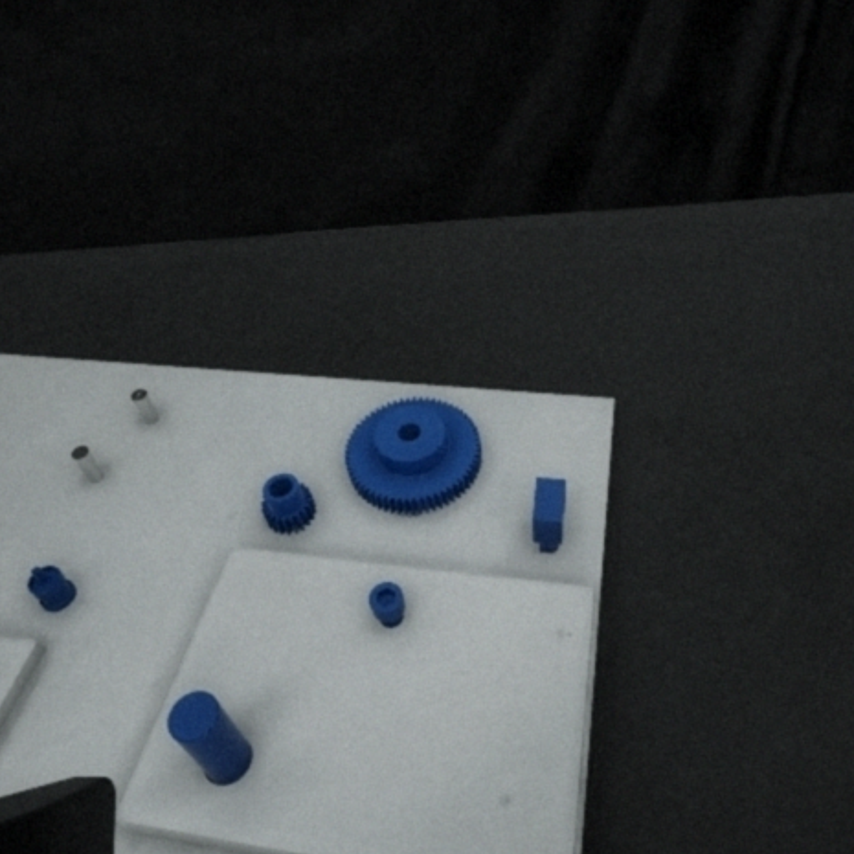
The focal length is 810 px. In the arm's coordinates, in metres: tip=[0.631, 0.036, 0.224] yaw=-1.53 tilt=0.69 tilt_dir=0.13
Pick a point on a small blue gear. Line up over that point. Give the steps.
Small blue gear: at (280, 507)
Where the gripper would land: below the image
Gap right in the image ≈ -0.102 m
Gap up in the image ≈ 0.177 m
Image right, in the arm's axes = (cos(yaw), sin(yaw)) = (cos(-1.53), sin(-1.53)) = (0.041, -0.999)
Image up, in the arm's axes = (-sin(yaw), cos(yaw)) = (0.999, 0.041)
Move = gap right × image right + gap up × image up = -0.102 × (0.041, -0.999) + 0.177 × (0.999, 0.041) = (0.173, 0.109) m
New position = tip + move = (0.631, 0.036) + (0.173, 0.109) = (0.804, 0.145) m
Distance to move = √(0.173² + 0.109²) = 0.204 m
Lined up before moving (within 0.02 m)? 0.204 ≥ 0.02, so no
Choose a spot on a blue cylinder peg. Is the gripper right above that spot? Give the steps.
Blue cylinder peg: at (219, 744)
Where the gripper would land: below the image
Gap right in the image ≈ -0.097 m
Gap up in the image ≈ 0.070 m
Image right, in the arm's axes = (cos(yaw), sin(yaw)) = (cos(-1.53), sin(-1.53)) = (0.041, -0.999)
Image up, in the arm's axes = (-sin(yaw), cos(yaw)) = (0.999, 0.041)
Move = gap right × image right + gap up × image up = -0.097 × (0.041, -0.999) + 0.070 × (0.999, 0.041) = (0.066, 0.100) m
New position = tip + move = (0.631, 0.036) + (0.066, 0.100) = (0.697, 0.136) m
Distance to move = √(0.066² + 0.100²) = 0.120 m
Lined up (within 0.02 m)? 0.120 ≥ 0.02, so no
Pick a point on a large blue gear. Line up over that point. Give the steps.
Large blue gear: at (384, 465)
Where the gripper would land: below the image
Gap right in the image ≈ -0.059 m
Gap up in the image ≈ 0.201 m
Image right, in the arm's axes = (cos(yaw), sin(yaw)) = (cos(-1.53), sin(-1.53)) = (0.041, -0.999)
Image up, in the arm's axes = (-sin(yaw), cos(yaw)) = (0.999, 0.041)
Move = gap right × image right + gap up × image up = -0.059 × (0.041, -0.999) + 0.201 × (0.999, 0.041) = (0.198, 0.067) m
New position = tip + move = (0.631, 0.036) + (0.198, 0.067) = (0.829, 0.103) m
Distance to move = √(0.198² + 0.067²) = 0.209 m
Lined up before moving (within 0.02 m)? 0.209 ≥ 0.02, so no
